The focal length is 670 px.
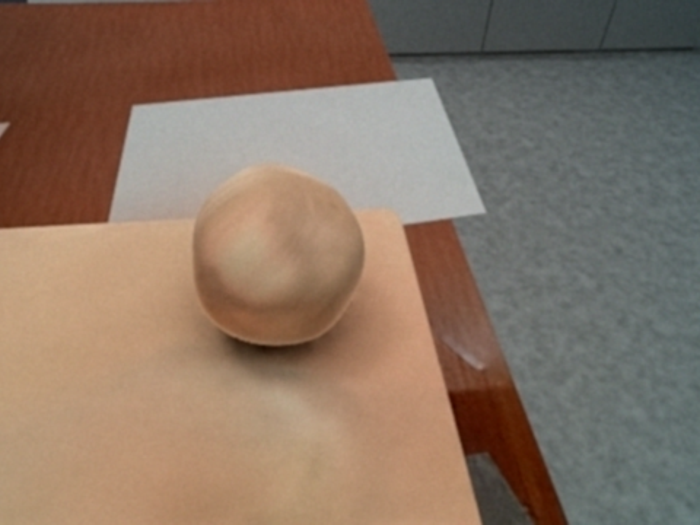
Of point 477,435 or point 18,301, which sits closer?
point 18,301

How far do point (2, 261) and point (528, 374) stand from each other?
1.191m

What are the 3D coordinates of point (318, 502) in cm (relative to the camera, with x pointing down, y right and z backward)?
(5.8, -0.8, -16.2)

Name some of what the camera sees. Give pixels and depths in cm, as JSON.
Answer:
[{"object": "beige ball", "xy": [289, 251], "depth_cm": 16.5}]

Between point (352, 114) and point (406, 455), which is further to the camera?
point (352, 114)

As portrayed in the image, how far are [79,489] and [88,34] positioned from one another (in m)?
0.471

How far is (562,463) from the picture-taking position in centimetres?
116.0

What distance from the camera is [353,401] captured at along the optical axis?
0.183 m

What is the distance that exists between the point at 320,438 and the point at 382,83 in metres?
0.378

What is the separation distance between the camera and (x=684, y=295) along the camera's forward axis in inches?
57.91

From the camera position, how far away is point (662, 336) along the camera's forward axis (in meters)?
1.382

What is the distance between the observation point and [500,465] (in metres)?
0.283

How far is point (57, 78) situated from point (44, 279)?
0.334 metres

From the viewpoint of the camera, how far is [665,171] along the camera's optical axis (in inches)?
70.98

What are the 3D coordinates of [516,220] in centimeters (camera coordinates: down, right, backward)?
(-10.0, 40.2, -162.0)

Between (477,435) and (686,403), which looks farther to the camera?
(686,403)

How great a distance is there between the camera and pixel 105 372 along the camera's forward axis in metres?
0.185

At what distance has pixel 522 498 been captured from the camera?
0.273m
